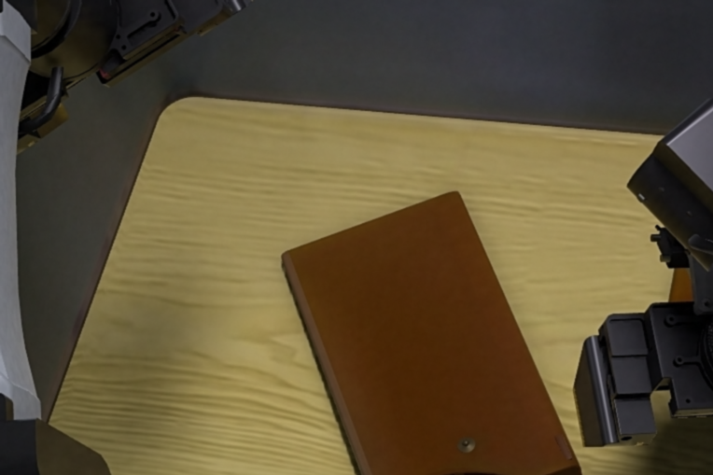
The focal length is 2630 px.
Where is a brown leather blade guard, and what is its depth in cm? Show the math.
Pixel: (435, 389)
Edge pixels: (340, 417), (528, 348)
Span in pixels = √((528 - 340)² + (417 - 348)²) = 200 px
Physical span ≈ 11.8 cm
Depth = focal length × physical span / span in pixels = 2630 × 11.8 / 200 = 155.2 cm
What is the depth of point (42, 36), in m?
1.193
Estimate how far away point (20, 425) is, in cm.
102.6
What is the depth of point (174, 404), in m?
1.592
